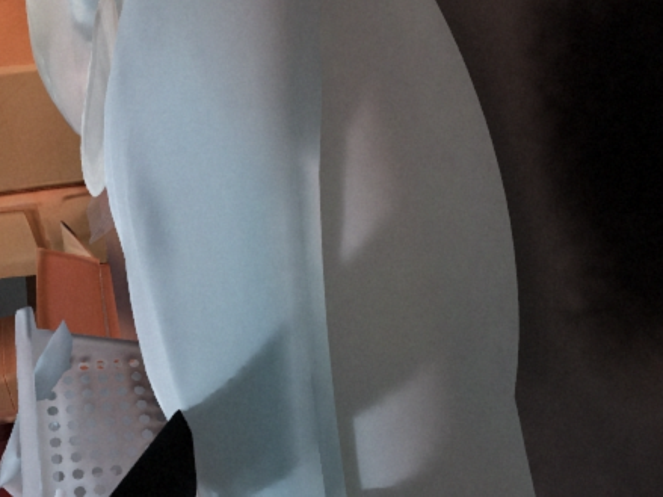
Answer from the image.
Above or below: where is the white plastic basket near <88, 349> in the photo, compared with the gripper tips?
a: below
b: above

b: above

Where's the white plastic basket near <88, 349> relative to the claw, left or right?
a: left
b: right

a: left

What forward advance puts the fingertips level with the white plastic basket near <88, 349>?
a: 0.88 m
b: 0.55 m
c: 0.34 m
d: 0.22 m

c: 0.34 m

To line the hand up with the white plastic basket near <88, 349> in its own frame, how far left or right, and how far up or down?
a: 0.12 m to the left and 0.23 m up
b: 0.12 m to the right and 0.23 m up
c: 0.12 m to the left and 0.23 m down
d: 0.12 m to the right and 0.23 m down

c: 0.12 m to the left and 0.23 m down

